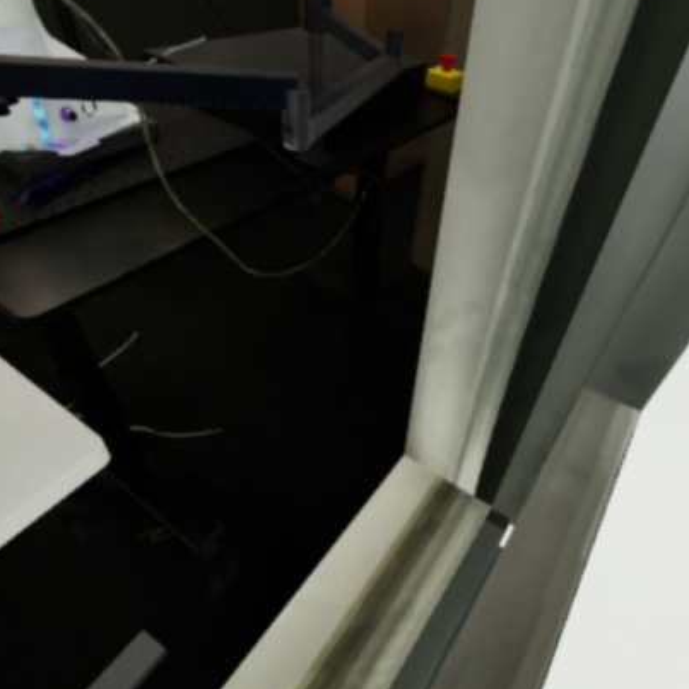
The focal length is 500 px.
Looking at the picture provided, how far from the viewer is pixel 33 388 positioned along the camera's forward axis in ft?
1.725

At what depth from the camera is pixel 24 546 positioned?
1.269m

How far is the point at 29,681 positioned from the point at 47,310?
0.913 m

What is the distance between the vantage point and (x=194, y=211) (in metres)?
0.749

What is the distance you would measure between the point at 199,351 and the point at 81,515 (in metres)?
0.609

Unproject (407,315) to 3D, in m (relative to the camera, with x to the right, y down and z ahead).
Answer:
(0.221, -0.099, 1.714)

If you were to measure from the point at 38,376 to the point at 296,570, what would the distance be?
1.020 m

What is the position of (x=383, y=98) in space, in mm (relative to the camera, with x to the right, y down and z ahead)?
(87, -524, 1079)

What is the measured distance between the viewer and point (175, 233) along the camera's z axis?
27.75 inches

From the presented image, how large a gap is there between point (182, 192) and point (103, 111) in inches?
5.97

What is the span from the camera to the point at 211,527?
1171 millimetres

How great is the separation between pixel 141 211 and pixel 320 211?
341 mm

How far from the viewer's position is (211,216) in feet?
2.433

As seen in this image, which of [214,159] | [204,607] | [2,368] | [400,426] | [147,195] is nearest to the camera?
[2,368]

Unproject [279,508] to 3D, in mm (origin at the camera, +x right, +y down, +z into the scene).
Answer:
(-167, 433, 1340)

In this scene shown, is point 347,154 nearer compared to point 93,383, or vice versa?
point 347,154

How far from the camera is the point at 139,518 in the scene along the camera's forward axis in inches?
51.93

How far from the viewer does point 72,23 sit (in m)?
1.007

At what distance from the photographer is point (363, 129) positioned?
101.4 centimetres

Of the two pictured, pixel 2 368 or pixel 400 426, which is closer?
pixel 2 368

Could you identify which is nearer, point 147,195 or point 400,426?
point 147,195

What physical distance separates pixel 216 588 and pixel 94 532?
1.121ft

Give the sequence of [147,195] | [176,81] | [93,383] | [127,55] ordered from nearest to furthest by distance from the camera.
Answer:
[176,81] < [147,195] < [93,383] < [127,55]
